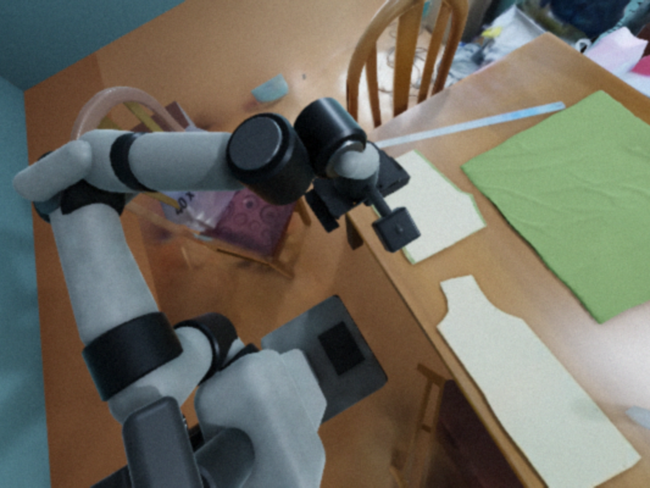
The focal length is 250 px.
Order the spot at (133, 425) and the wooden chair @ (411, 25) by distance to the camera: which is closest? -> The spot at (133, 425) sits closer.
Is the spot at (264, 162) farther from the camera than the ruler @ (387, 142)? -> No
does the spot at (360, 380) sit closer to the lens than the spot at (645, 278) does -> No
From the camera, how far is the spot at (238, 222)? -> 114.6 cm or so.
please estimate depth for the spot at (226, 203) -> Maybe 113.1 cm.
